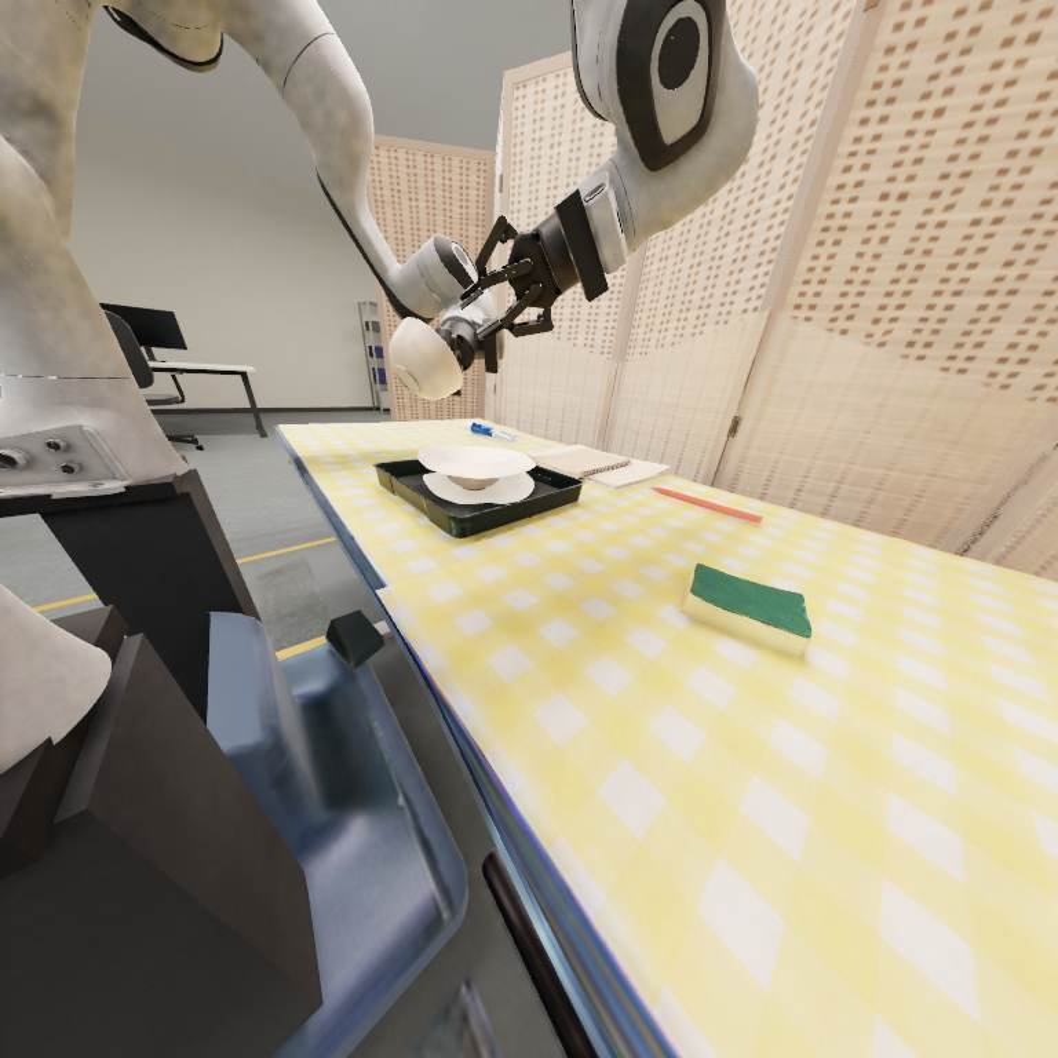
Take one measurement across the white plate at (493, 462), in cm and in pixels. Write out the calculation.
Real size ~ 19.0 cm
Edges: (421, 462), (534, 462)
Apparent size = 534 - 421 = 113 px
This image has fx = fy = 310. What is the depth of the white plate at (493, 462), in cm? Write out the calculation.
Distance from the camera = focal length * real size / apparent size = 310 * 19.0 / 113 = 52.1 cm
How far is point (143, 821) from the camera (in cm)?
18.5
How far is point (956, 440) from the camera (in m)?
0.597
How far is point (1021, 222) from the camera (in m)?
0.480
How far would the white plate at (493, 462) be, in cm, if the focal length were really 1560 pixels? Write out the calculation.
Distance from the camera = focal length * real size / apparent size = 1560 * 19.0 / 113 = 262.3 cm
